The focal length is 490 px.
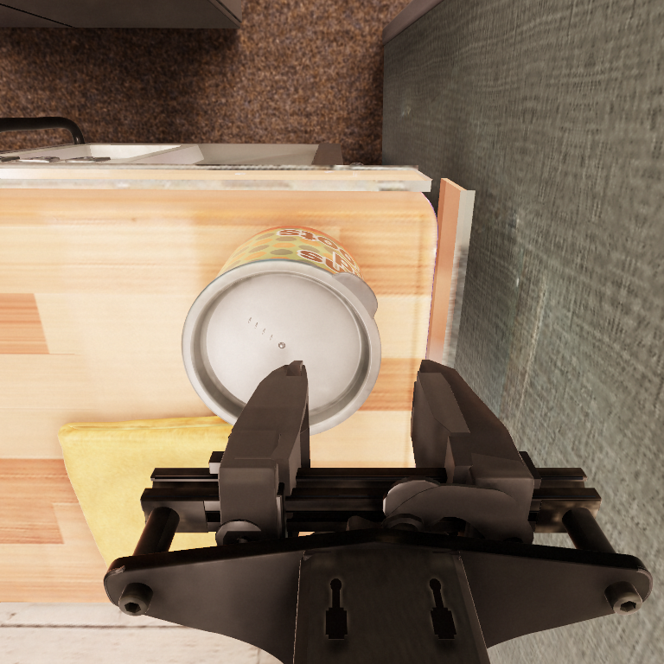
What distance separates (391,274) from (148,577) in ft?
0.491

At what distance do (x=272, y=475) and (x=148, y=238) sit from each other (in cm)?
13.9

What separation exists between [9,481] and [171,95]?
565 millimetres

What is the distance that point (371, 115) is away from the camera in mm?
666

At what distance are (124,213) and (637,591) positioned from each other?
20.1cm

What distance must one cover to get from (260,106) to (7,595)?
599 mm

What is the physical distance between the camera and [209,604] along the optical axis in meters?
0.092

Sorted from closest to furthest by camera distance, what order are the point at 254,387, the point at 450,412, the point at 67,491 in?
the point at 450,412 < the point at 254,387 < the point at 67,491

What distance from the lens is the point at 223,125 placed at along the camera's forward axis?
2.204 feet

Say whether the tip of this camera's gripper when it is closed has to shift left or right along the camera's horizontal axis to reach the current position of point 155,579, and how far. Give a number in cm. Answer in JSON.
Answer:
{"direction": "left", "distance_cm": 4.1}

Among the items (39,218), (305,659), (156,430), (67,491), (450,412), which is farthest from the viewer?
(67,491)

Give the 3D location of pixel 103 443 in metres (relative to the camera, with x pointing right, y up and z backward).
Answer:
(-0.106, -0.052, -0.228)

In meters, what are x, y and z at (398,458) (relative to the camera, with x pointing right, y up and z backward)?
(0.034, -0.064, -0.248)

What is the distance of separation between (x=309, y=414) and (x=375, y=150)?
0.585m

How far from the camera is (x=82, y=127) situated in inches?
26.50

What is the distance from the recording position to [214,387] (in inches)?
6.76

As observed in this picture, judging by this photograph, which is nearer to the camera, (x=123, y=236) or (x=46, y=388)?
(x=123, y=236)

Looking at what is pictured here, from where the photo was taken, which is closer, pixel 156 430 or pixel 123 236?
pixel 123 236

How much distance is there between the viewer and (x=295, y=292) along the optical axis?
0.159 m

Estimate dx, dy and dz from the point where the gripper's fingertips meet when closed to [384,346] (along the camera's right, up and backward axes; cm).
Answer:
(1.5, 1.3, -7.4)

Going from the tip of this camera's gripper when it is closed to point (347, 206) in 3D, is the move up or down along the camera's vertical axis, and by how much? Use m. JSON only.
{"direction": "up", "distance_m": 0.070}

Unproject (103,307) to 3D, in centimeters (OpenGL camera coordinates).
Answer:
(-10.0, 1.1, -21.5)

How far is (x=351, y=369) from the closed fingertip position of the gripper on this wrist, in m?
0.023

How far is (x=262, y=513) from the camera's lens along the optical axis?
0.099 meters

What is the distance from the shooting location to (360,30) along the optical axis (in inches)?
24.61

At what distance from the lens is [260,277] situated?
157 mm

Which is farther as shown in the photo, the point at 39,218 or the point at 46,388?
the point at 46,388
